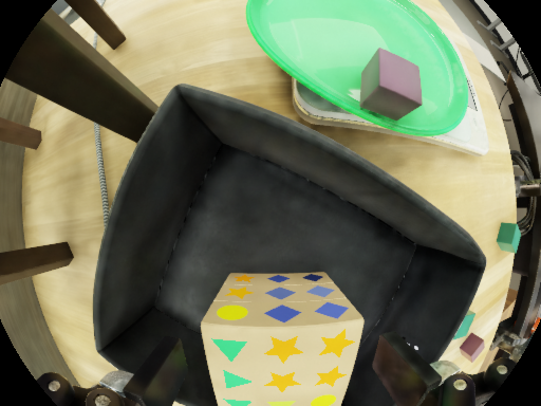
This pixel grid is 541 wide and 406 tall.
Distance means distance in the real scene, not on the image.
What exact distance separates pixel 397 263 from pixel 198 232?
129 mm

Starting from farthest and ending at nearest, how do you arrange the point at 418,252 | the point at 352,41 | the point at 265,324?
1. the point at 418,252
2. the point at 352,41
3. the point at 265,324

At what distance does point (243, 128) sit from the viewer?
0.070 m

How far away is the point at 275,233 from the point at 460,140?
0.505 ft

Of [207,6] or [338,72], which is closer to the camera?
[338,72]

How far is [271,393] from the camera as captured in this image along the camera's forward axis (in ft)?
0.181

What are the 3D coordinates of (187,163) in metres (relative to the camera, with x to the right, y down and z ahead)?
(-0.039, -0.019, 0.089)

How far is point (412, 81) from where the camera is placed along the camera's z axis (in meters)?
0.068

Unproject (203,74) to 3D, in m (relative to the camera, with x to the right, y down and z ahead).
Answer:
(-0.051, -0.097, 0.126)

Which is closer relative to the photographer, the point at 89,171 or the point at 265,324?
the point at 265,324

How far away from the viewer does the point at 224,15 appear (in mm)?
127

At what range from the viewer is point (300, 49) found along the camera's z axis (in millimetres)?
94

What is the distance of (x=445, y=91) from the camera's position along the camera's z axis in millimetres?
95

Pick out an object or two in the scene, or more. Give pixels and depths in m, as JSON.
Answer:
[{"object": "purple cube", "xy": [384, 80], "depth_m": 0.069}, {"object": "wooden cube", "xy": [306, 354], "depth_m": 0.055}]

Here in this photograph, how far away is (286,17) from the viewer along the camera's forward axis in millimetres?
95

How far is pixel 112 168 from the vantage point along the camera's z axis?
0.125 meters

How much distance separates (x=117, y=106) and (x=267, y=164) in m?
0.085
